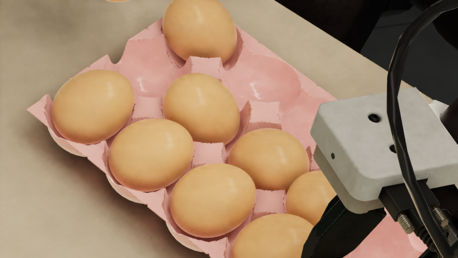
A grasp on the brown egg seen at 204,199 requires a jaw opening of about 4.8 centimetres.
